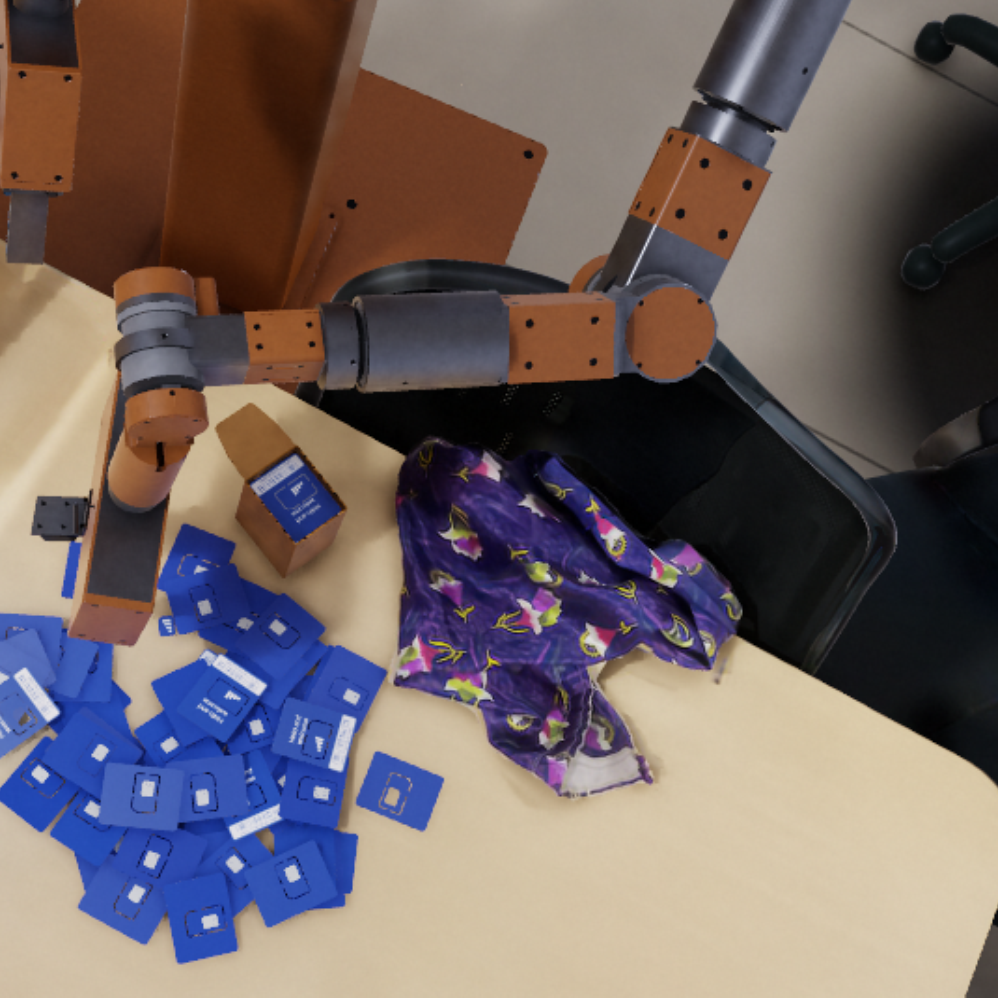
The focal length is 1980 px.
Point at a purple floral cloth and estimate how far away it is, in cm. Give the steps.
Pixel: (497, 644)
Endpoints: (469, 708), (607, 501)
Size in the image = sqrt((607 - 469)^2 + (708 - 501)^2) = 249 px
True size: about 18.8 cm
Depth = focal length * true size / size in the image = 1980 * 18.8 / 249 = 149.5 cm
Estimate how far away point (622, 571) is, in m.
1.502
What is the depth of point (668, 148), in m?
1.246
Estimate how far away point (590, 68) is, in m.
2.678
